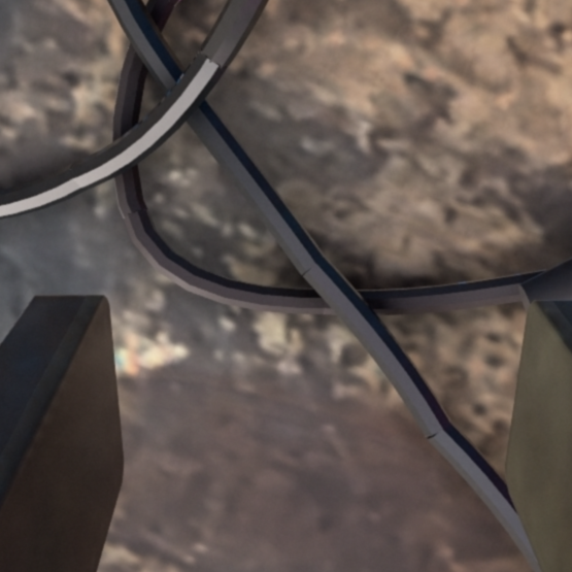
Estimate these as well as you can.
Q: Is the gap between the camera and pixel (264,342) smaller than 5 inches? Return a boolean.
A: False
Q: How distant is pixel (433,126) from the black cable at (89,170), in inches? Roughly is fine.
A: 4 inches
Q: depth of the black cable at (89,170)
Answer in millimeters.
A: 212 millimeters
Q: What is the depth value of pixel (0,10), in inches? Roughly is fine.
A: 9 inches
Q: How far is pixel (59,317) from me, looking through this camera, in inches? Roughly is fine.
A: 3 inches
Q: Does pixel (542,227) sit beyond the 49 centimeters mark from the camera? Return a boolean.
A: False
